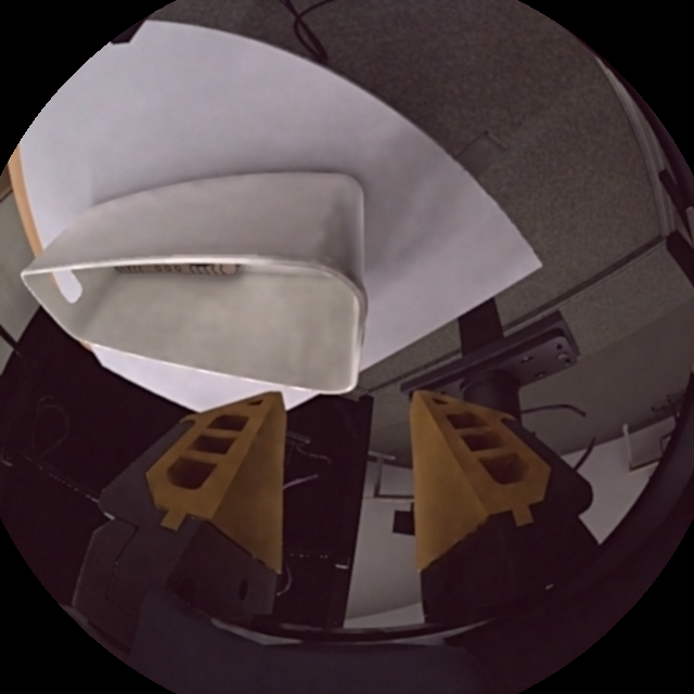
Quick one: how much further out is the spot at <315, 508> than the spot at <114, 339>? 1.283 metres
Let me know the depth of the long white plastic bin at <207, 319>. 0.174 metres
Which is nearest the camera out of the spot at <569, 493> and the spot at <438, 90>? The spot at <569, 493>
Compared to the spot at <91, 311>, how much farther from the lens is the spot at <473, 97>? 0.225 metres
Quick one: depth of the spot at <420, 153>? 0.112 metres
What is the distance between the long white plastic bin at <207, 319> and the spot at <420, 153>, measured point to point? 0.173 metres
